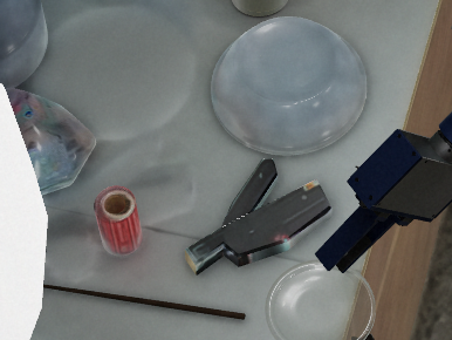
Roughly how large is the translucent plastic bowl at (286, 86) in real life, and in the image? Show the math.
True span: about 18.3 cm
Edge pixels: (237, 140), (340, 36)
Apparent span = sqrt((340 - 237)^2 + (140 - 36)^2) = 146 px
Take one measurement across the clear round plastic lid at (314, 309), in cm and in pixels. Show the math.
True span: about 13.1 cm
Edge pixels: (265, 298), (373, 324)
Apparent span = sqrt((373 - 265)^2 + (324 - 298)^2) = 111 px
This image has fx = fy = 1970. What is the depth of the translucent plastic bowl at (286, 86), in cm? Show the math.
Distance from the camera = focal length * true span / apparent span = 1970 * 18.3 / 146 = 246.9 cm
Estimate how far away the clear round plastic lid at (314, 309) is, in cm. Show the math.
Distance from the camera = focal length * true span / apparent span = 1970 * 13.1 / 111 = 232.5 cm
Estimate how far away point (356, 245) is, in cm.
223.1
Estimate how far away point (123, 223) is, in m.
2.29
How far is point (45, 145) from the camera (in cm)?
238.2
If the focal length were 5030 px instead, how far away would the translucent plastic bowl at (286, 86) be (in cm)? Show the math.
Distance from the camera = focal length * true span / apparent span = 5030 * 18.3 / 146 = 630.5 cm
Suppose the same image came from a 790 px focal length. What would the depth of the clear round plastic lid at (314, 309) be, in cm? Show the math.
Distance from the camera = focal length * true span / apparent span = 790 * 13.1 / 111 = 93.2 cm
